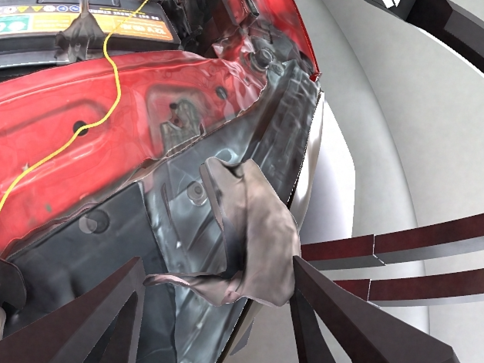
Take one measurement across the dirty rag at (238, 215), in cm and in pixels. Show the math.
True size ≈ 7.0 cm
Opposite edges: (213, 305), (254, 161)
Apparent size = √((254 − 213)² + (305 − 161)²) = 150 px
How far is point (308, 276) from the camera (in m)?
0.085
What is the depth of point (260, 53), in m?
0.272
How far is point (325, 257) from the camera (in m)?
0.549
